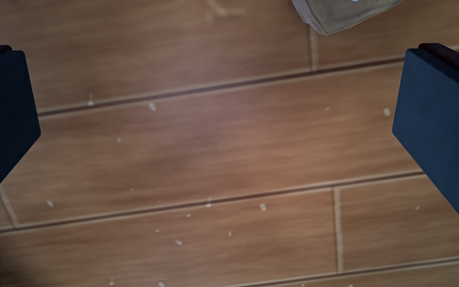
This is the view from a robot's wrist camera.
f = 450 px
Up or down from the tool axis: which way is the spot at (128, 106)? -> Down
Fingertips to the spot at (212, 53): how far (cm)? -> 38.4 centimeters
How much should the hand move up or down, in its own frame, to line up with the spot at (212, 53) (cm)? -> Down: 9.5 centimeters
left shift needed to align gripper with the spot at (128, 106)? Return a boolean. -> True
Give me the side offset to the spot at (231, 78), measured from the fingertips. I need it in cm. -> Right: 1.2 centimeters
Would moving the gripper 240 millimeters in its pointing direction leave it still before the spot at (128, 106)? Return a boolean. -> True
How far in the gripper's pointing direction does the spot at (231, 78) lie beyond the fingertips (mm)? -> 372 millimeters
